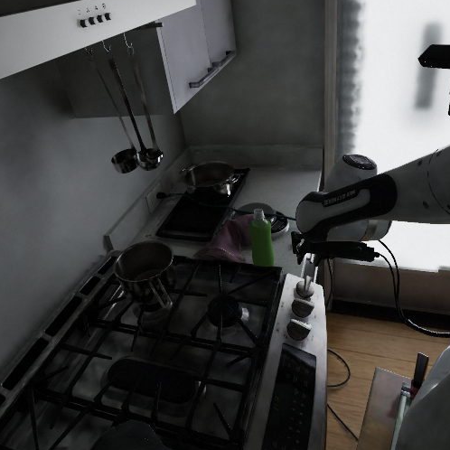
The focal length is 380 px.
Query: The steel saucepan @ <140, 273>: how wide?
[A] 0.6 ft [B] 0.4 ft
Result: [A] 0.6 ft
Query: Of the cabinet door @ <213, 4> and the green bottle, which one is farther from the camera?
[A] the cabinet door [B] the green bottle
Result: [A] the cabinet door
